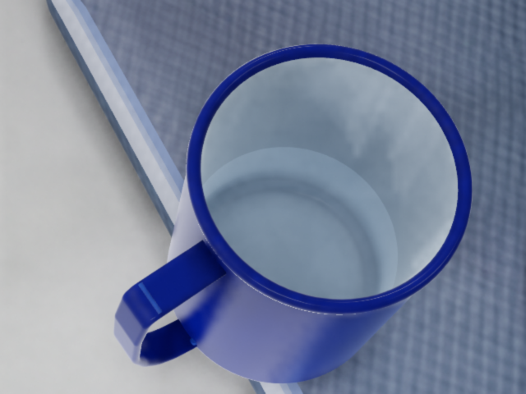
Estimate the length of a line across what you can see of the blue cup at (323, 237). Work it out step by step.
Real size: about 6.5 cm
Edges: (184, 179), (429, 282)
Size in pixels = sqrt((429 - 184)^2 + (282 - 179)^2) = 266 px
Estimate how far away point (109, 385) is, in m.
0.346
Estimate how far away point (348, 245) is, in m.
0.352
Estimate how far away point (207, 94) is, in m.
0.369
